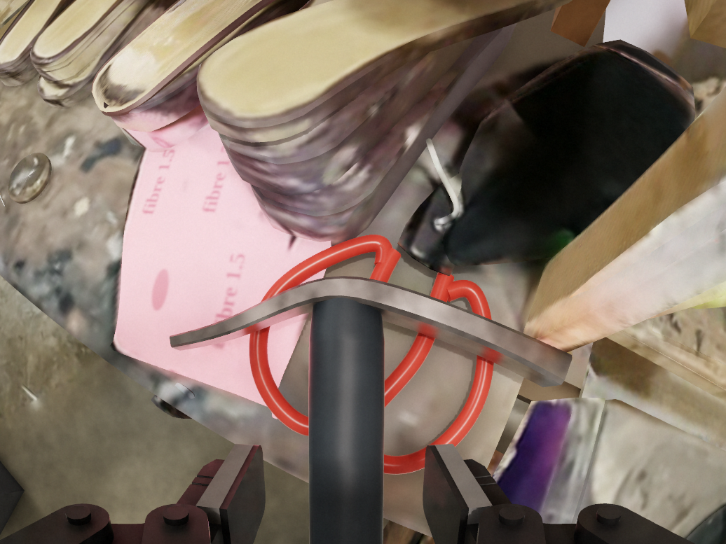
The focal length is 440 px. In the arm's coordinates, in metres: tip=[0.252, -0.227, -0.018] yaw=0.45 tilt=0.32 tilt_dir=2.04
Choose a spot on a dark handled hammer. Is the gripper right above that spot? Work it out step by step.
Dark handled hammer: at (342, 379)
Going straight down, the gripper lands at: (344, 461)
Gap right in the image: about -0.001 m
Gap up in the image: about 0.033 m
Image right, in the arm's axes = (cos(yaw), sin(yaw)) = (cos(0.45), sin(0.45)) = (0.900, 0.435)
Image up, in the arm's axes = (-sin(yaw), cos(yaw)) = (-0.435, 0.900)
Move = gap right * image right + gap up * image up = -0.001 * (0.900, 0.435) + 0.033 * (-0.435, 0.900) = (-0.015, 0.029) m
New position = tip + move = (0.252, -0.227) + (-0.015, 0.029) = (0.237, -0.198) m
Length of the move = sqrt((-0.015)^2 + 0.029^2) = 0.033 m
Lined up (within 0.02 m)? 0.033 >= 0.02, so no
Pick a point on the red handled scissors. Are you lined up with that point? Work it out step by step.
Red handled scissors: at (428, 239)
Going straight down, the gripper lands at: (344, 461)
Gap right in the image: about 0.041 m
Gap up in the image: about 0.100 m
Image right, in the arm's axes = (cos(yaw), sin(yaw)) = (cos(0.45), sin(0.45)) = (0.900, 0.435)
Image up, in the arm's axes = (-sin(yaw), cos(yaw)) = (-0.435, 0.900)
Move = gap right * image right + gap up * image up = 0.041 * (0.900, 0.435) + 0.100 * (-0.435, 0.900) = (-0.007, 0.108) m
New position = tip + move = (0.252, -0.227) + (-0.007, 0.108) = (0.245, -0.119) m
Length of the move = sqrt((-0.007)^2 + 0.108^2) = 0.108 m
Lined up (within 0.02 m)? 0.108 >= 0.02, so no
